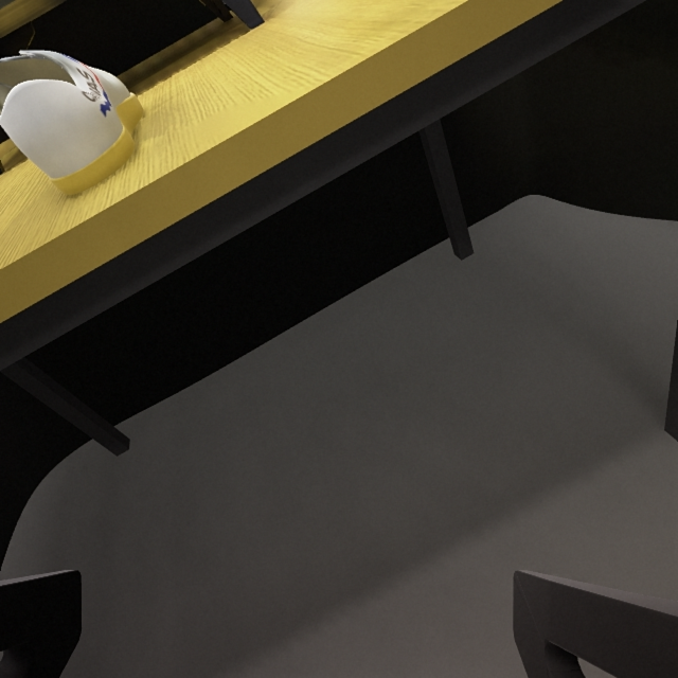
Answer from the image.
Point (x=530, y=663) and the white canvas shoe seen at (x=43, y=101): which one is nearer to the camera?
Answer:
point (x=530, y=663)
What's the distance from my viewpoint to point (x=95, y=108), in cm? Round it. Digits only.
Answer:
29
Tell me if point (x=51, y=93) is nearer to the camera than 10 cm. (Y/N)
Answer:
N
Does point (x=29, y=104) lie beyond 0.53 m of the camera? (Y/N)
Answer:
N
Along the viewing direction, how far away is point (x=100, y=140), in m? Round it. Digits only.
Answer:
0.29
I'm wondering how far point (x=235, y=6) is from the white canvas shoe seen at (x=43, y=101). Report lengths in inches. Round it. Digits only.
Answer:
14
